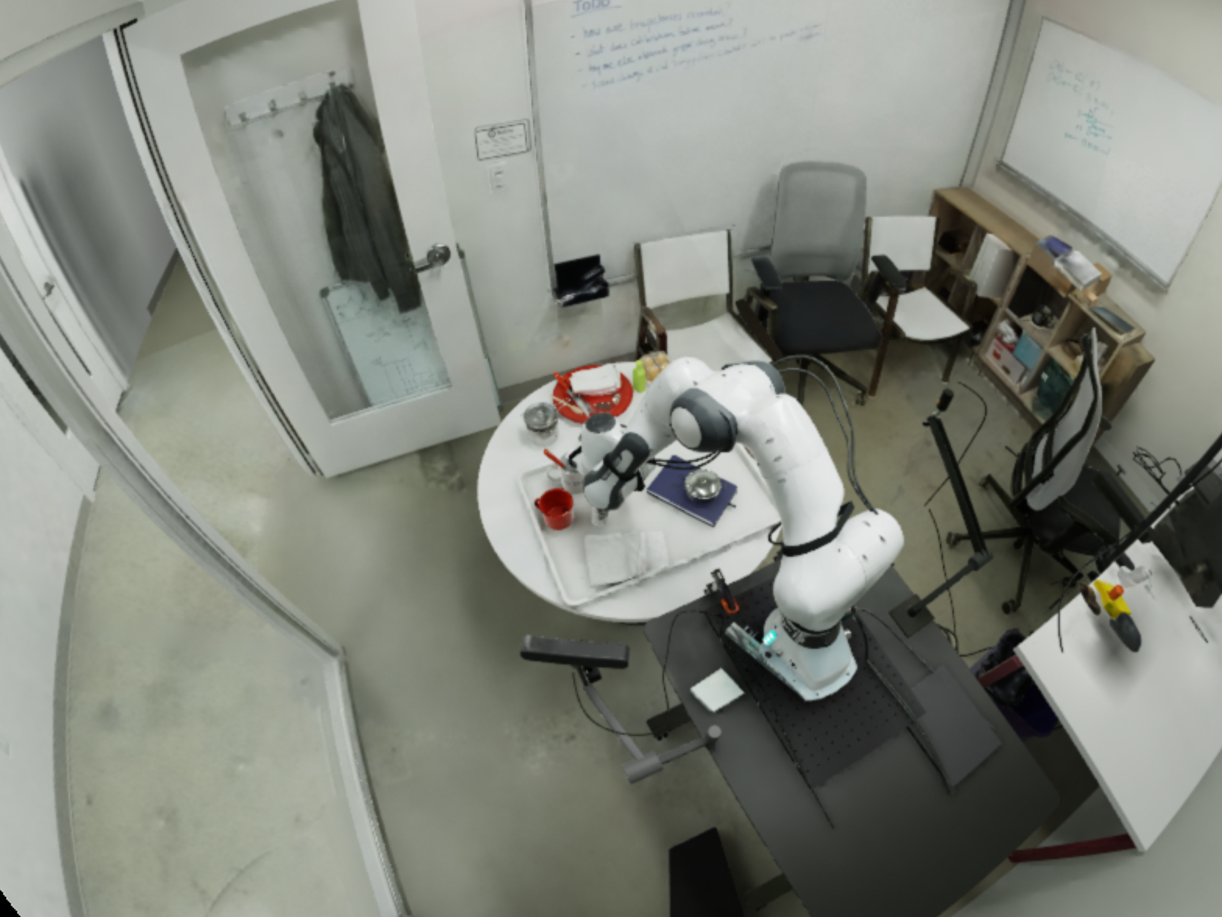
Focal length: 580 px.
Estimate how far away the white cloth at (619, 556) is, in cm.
150.8
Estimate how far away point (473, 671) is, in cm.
187.7
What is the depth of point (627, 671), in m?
1.93
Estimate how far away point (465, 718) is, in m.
1.75
